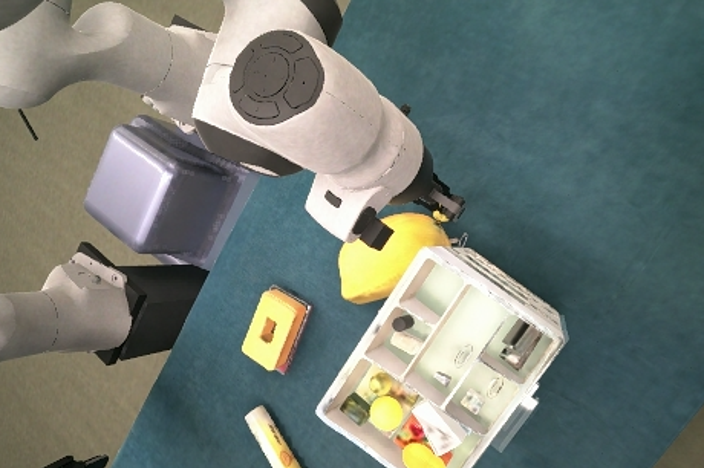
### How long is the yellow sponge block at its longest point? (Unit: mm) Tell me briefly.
At full length, the yellow sponge block measures close to 119 mm.

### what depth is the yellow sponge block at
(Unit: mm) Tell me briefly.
Measured from the camera, the yellow sponge block is 791 mm away.

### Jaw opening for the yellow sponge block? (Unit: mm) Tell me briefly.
The real-world width of the yellow sponge block is close to 77 mm.

